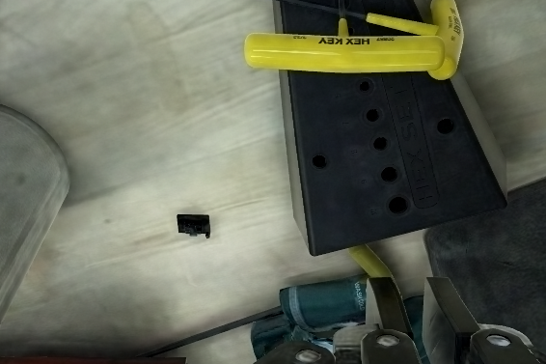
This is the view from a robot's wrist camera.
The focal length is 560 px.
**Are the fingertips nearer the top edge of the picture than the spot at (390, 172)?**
No.

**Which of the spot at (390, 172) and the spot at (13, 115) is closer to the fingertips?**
The spot at (390, 172) is closer.

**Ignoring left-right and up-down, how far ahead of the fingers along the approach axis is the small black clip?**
I'd say 9 inches.

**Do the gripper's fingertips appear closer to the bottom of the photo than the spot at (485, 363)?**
No.

